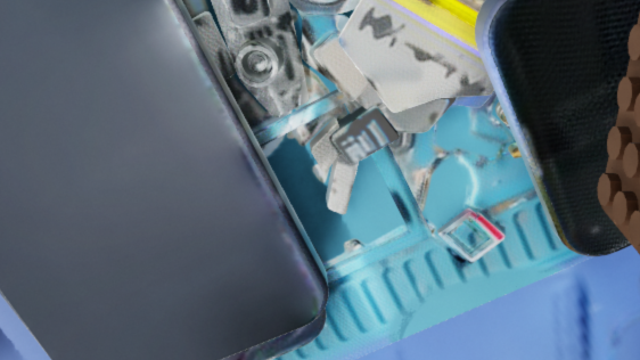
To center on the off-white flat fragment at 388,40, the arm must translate right.
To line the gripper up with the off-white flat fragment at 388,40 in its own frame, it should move 0.041 m right and 0.031 m down.
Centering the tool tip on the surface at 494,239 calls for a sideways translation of 0.075 m right.
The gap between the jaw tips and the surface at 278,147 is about 0.141 m.
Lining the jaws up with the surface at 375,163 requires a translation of 0.042 m right and 0.066 m down.
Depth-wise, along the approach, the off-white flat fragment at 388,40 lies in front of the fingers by 0.115 m.
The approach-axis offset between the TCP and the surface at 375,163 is 0.123 m.
